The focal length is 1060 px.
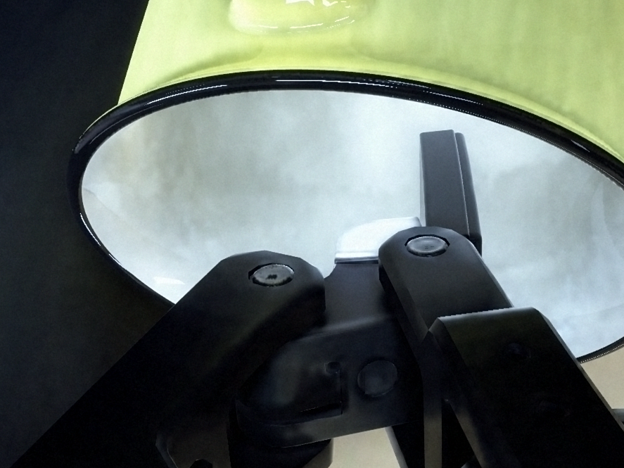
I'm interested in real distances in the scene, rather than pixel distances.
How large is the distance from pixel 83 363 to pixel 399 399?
0.289 feet

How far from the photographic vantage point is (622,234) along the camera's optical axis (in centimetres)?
17.1

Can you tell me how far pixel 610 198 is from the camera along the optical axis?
0.181m

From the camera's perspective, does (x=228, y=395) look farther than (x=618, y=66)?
No

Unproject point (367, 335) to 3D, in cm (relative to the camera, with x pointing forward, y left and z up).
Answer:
(12.2, -0.6, -1.2)

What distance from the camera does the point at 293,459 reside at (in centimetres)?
12.7

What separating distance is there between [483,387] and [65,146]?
0.449ft

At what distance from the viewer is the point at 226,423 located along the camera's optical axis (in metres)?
0.123

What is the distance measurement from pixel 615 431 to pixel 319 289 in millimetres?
42

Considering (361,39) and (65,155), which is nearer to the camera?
(361,39)

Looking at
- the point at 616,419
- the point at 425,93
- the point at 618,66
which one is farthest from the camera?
the point at 618,66

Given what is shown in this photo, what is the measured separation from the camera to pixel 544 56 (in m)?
0.137

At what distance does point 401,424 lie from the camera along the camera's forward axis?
130 mm

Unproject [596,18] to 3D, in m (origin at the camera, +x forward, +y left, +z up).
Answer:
(0.145, -0.039, 0.030)

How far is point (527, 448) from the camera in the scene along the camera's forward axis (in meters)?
0.086

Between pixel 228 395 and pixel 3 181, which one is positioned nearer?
pixel 228 395

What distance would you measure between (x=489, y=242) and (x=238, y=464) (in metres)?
0.094

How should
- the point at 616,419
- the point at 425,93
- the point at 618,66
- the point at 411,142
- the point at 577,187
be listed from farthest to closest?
the point at 411,142
the point at 577,187
the point at 618,66
the point at 425,93
the point at 616,419

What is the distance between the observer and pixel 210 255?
19.9 centimetres

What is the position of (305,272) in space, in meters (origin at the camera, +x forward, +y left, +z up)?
(0.122, 0.001, -0.004)

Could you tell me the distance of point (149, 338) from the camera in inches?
4.40

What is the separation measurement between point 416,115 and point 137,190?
0.073 metres
